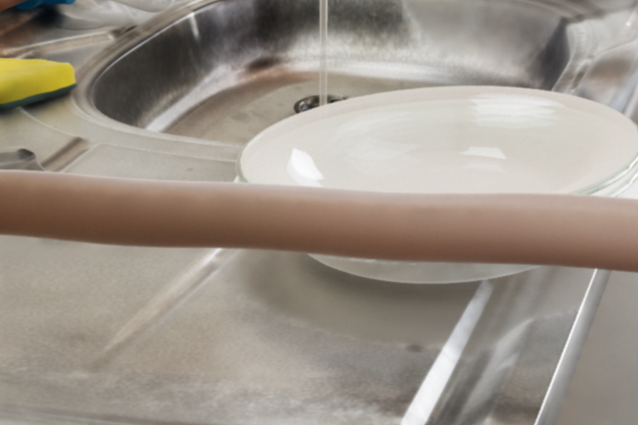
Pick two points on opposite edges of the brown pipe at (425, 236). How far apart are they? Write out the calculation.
True size ~ 2.5 cm
Edges: (424, 262), (427, 193)
Size in pixels = sqrt((427 - 424)**2 + (262 - 193)**2) = 69 px
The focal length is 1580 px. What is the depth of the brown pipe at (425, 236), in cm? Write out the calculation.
Distance = focal length * true size / size in pixels = 1580 * 2.5 / 69 = 57.2 cm
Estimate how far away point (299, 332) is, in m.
0.75
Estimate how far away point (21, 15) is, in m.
1.24
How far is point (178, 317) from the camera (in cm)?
76.7
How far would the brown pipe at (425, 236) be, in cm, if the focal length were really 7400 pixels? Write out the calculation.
Distance = focal length * true size / size in pixels = 7400 * 2.5 / 69 = 268.1 cm
